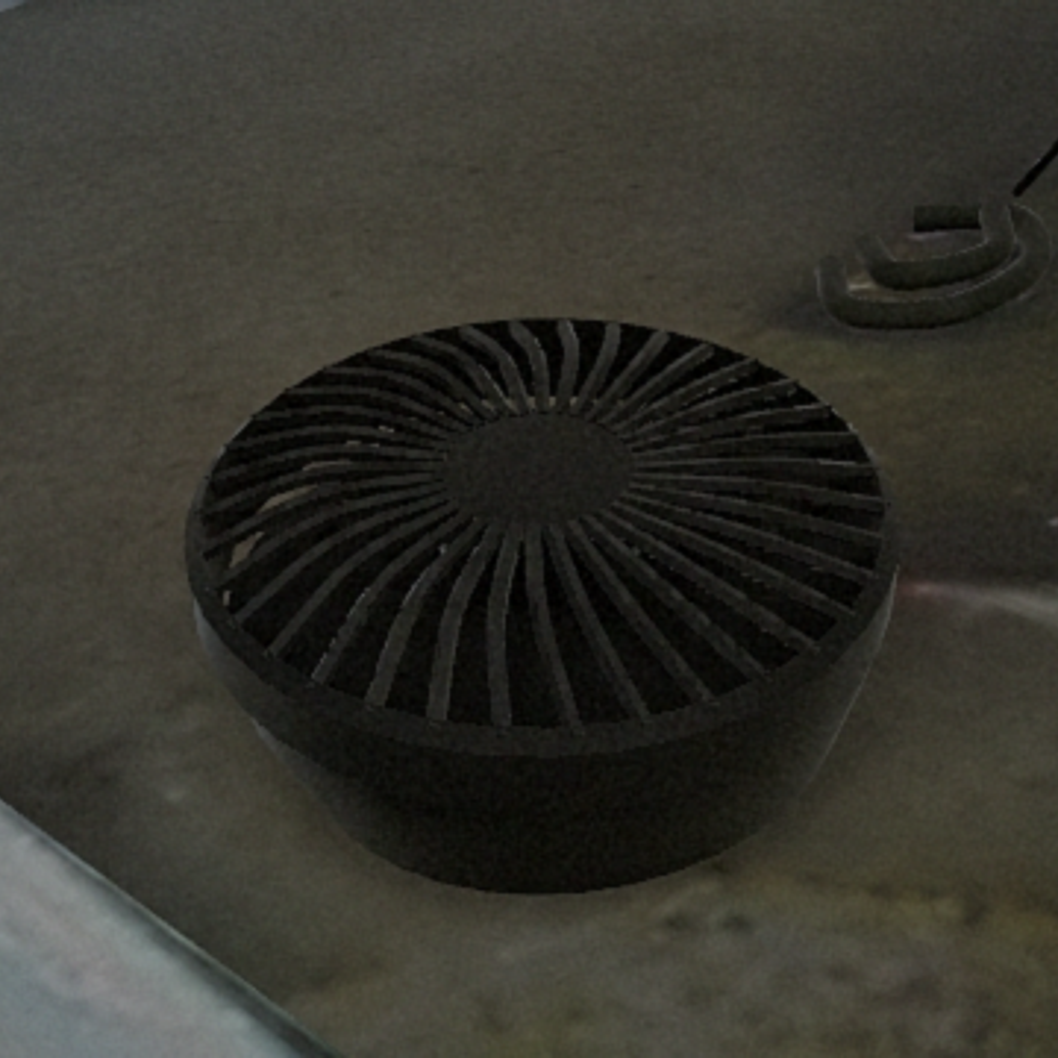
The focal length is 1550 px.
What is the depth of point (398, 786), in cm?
39.2
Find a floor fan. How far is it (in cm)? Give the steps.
Location: (527, 633)
Endpoints: (188, 579), (884, 632)
Size in the image = √((884 - 188)² + (632 - 579)²) = 698 px
Real size ≈ 18.7 cm
Distance from the camera = focal length · real size / size in the image = 1550 · 18.7 / 698 = 41.5 cm
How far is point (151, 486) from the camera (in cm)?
65.8
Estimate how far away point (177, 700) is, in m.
0.525
